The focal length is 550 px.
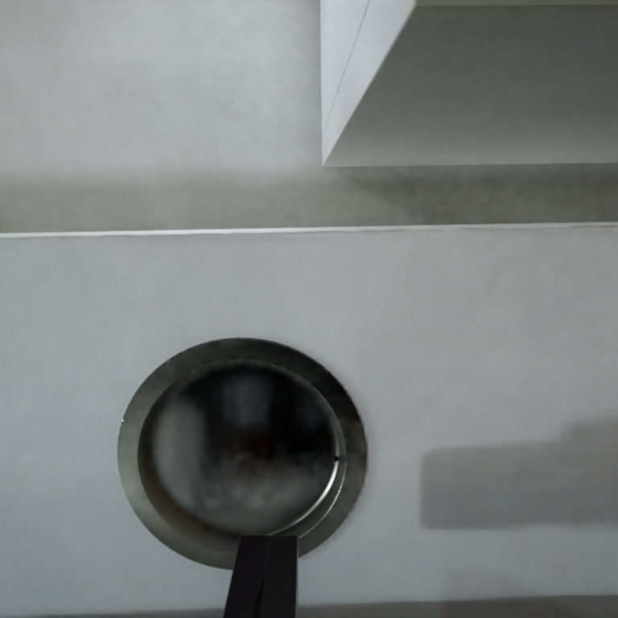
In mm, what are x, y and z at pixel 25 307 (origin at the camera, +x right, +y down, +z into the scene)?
(-67, 0, 131)

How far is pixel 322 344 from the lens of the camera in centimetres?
13.4

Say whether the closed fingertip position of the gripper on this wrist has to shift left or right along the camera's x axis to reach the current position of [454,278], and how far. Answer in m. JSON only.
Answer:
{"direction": "right", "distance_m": 0.042}

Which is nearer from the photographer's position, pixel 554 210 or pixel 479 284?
pixel 479 284

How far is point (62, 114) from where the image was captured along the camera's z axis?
0.735 meters

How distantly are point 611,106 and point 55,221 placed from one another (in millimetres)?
678

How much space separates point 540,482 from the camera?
14.2 centimetres

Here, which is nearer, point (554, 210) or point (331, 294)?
point (331, 294)

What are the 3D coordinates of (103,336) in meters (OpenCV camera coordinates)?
(-0.049, 0.007, 0.132)

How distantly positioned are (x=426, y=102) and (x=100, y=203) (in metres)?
0.559

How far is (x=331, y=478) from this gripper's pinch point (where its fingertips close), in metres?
0.039

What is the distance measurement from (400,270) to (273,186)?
2.133ft

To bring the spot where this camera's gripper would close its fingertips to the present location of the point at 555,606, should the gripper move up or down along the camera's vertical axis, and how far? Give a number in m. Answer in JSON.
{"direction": "down", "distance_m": 0.026}

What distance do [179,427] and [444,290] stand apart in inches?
2.95

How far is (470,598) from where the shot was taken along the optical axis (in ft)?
0.482

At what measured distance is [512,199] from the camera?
2.523 feet

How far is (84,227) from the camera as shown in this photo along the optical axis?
76.1cm

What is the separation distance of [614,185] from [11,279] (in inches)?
32.51

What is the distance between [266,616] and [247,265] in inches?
2.91

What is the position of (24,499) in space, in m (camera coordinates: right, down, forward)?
(-0.072, 0.048, 0.139)

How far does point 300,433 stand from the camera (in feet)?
0.468

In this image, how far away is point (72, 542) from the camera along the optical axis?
141mm

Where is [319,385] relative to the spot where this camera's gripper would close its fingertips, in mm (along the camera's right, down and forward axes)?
(10, -35, 25)

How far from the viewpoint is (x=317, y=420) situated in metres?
0.142

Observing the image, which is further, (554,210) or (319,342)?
(554,210)
